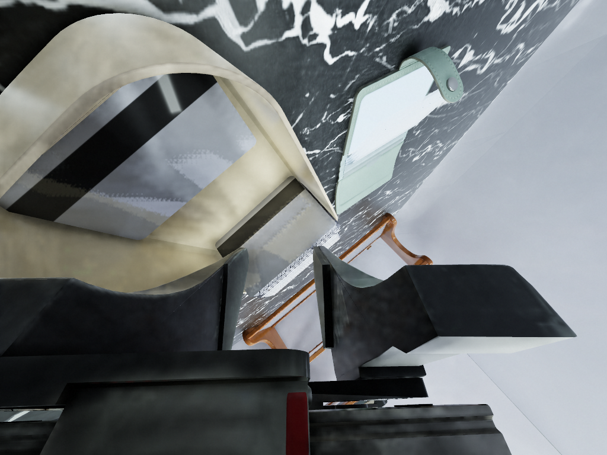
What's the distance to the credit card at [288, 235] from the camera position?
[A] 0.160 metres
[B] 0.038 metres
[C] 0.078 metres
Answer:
[A] 0.160 metres
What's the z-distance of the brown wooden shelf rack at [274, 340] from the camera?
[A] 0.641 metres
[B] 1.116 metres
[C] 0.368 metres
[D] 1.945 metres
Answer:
[A] 0.641 metres
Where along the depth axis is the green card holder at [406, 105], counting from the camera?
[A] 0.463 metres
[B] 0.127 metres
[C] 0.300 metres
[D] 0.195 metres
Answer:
[D] 0.195 metres
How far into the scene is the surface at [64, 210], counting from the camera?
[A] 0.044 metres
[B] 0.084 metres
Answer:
[B] 0.084 metres
